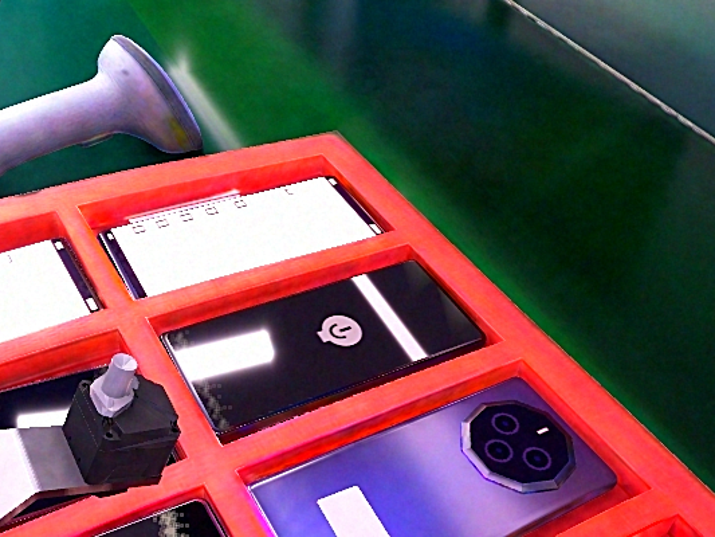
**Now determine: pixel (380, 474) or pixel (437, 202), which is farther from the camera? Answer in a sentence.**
Pixel (437, 202) lies farther out.

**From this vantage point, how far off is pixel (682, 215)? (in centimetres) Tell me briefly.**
Roughly 64.8 centimetres.

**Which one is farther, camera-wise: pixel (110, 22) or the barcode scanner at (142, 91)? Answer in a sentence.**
That's pixel (110, 22).

